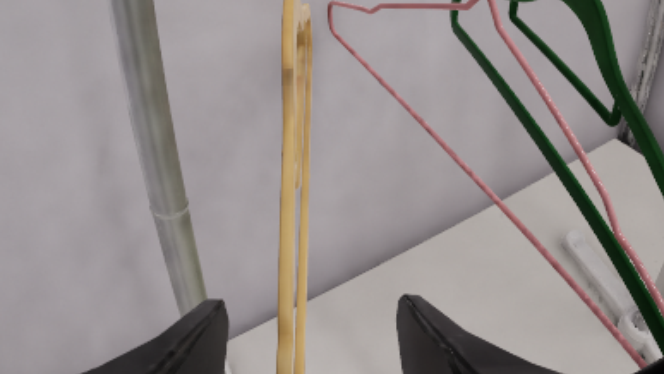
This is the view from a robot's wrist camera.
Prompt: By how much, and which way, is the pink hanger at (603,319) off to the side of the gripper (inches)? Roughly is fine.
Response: right: 6

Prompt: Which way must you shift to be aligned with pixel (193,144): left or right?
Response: left

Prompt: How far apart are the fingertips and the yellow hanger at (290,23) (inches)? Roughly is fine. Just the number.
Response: 6

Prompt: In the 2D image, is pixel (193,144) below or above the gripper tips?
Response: above

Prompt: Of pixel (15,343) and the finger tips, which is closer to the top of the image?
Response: the finger tips

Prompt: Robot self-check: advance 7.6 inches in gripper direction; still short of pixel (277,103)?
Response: yes

